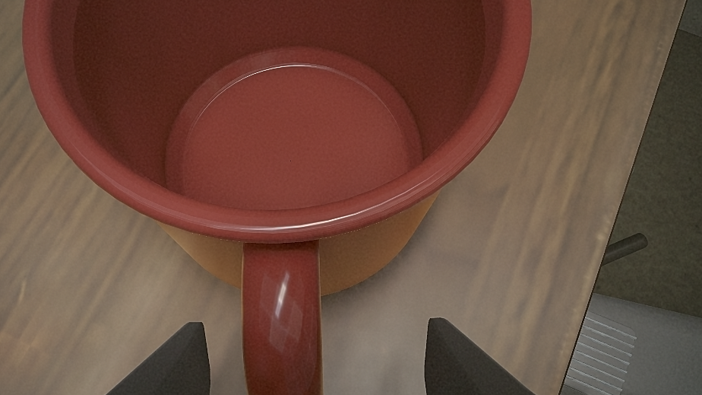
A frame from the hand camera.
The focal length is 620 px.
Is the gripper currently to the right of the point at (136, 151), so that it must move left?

Yes.

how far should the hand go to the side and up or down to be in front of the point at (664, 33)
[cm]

11.4 cm right / 2.9 cm up.

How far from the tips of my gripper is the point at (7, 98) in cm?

14.2 cm.

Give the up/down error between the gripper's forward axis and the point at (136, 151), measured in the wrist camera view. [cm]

1.8 cm up.

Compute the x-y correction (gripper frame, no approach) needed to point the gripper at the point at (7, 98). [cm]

9.8 cm left / 1.2 cm up.

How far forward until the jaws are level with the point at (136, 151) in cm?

4.9 cm.

